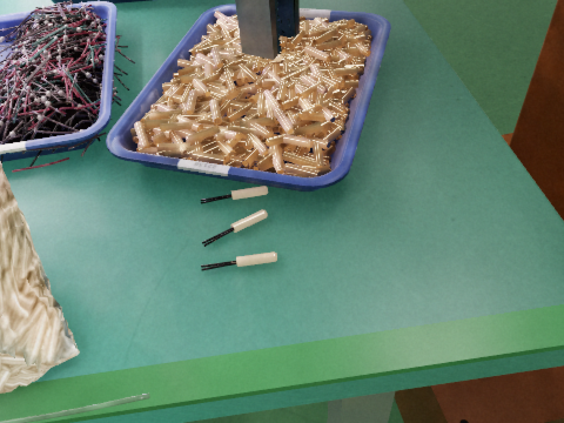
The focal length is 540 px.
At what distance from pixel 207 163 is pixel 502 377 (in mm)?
622

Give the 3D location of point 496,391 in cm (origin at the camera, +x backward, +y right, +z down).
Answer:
(-75.7, 29.4, 24.8)

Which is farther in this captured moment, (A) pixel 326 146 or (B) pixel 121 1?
(B) pixel 121 1

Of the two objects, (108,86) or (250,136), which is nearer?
(250,136)

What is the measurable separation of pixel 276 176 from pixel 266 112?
0.221ft

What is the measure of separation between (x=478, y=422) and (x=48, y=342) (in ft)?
2.10

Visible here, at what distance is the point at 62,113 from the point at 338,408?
30.4 centimetres

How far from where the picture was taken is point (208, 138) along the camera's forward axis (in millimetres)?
362

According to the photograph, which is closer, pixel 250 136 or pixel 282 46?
pixel 250 136

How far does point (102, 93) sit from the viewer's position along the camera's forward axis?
0.40 metres

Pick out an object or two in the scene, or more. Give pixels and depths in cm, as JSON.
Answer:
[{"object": "cream cylindrical component", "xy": [263, 256], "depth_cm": 30.2}]

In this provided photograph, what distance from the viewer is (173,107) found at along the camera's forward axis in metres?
0.38

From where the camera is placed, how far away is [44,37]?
0.42 metres

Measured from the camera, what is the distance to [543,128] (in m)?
0.75

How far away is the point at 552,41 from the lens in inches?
27.50

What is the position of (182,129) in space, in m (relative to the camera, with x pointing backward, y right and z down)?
(-0.359, -0.067, -0.055)

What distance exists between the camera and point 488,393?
0.76m

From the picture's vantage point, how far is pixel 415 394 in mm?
842
